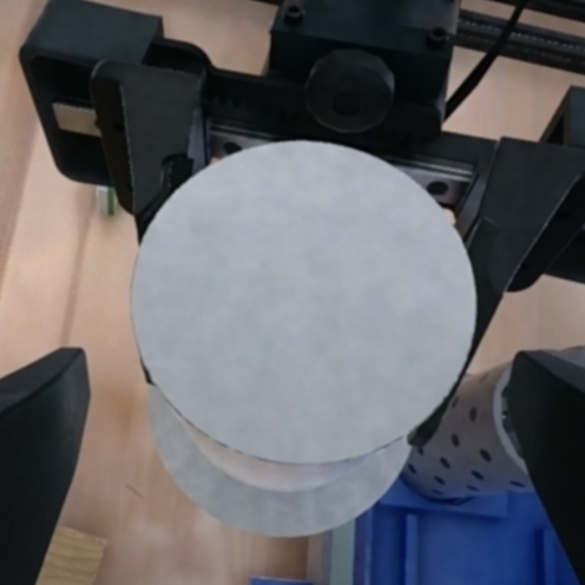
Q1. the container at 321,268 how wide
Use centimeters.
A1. 5.6cm.

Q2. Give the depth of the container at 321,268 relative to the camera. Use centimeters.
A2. 11.1cm.

